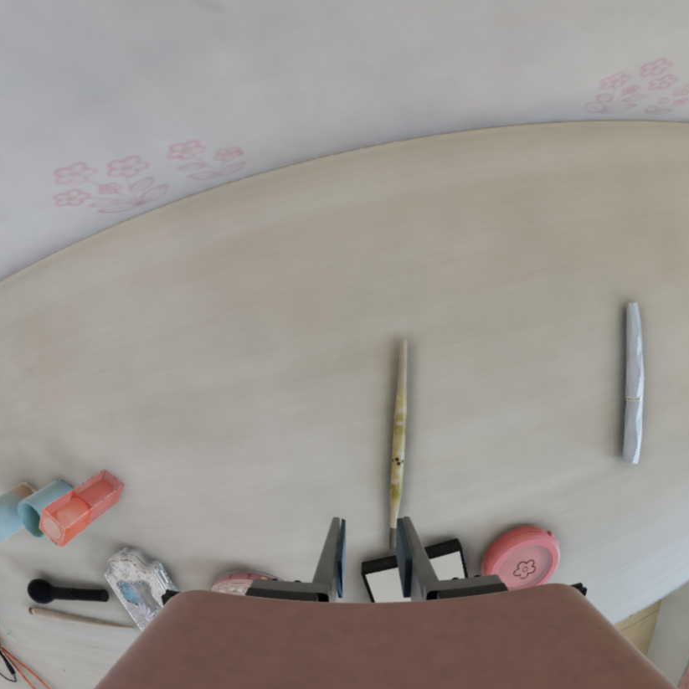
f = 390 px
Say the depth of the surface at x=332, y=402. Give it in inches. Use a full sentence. The camera sees the surface at x=332, y=402 at a depth of 9.4 in.
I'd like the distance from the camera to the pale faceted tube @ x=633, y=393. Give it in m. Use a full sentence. The pale faceted tube @ x=633, y=393 has a depth from the camera of 0.220 m.
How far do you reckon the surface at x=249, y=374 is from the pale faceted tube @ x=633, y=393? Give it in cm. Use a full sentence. Measured in 3D, the distance from the surface at x=249, y=374 to the pale faceted tube @ x=633, y=393 is 26.2 cm.
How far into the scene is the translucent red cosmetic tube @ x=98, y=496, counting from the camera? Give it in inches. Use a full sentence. The camera is separated from the translucent red cosmetic tube @ x=98, y=496 by 8.7 in.
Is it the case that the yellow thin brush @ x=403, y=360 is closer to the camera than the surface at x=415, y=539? no
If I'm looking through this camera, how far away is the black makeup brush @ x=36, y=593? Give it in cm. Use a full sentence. From the lens, the black makeup brush @ x=36, y=593 is about 24.2 cm away.
